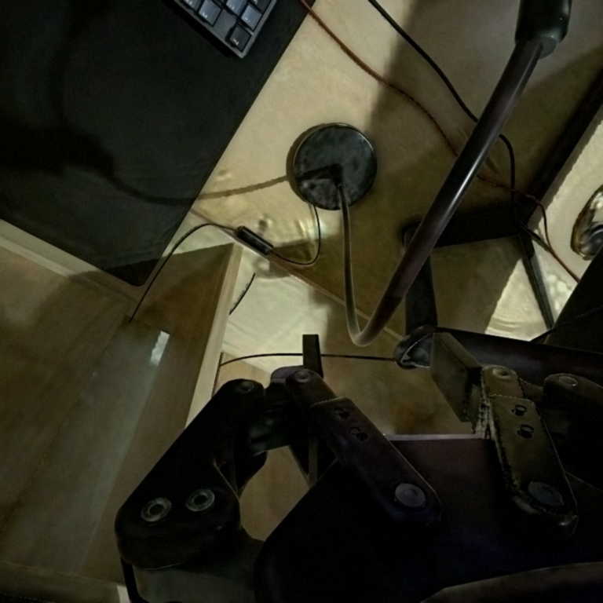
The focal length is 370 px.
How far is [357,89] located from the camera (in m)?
0.48

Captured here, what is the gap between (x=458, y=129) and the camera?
51.3 cm

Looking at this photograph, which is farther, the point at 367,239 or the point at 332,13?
the point at 367,239

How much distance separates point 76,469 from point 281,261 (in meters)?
0.42

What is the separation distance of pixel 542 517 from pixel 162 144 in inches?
22.09

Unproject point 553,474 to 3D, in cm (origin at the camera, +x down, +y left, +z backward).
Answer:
(3.5, -5.1, -7.4)

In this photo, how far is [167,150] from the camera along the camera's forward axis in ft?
1.68

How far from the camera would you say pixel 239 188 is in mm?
557

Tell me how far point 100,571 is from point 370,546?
372 mm

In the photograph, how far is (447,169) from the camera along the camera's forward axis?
0.55 metres

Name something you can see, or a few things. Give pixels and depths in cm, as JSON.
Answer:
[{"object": "black gooseneck desk lamp", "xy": [326, 166], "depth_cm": 52.0}]

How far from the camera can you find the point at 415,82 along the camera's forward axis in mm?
478

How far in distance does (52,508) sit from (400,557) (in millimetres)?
551

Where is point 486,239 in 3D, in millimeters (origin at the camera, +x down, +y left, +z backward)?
(-100, -296, -594)

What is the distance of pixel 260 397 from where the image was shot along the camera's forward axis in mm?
113

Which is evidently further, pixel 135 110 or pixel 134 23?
pixel 135 110

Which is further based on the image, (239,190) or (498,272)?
(498,272)

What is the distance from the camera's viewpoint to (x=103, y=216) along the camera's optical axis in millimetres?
556
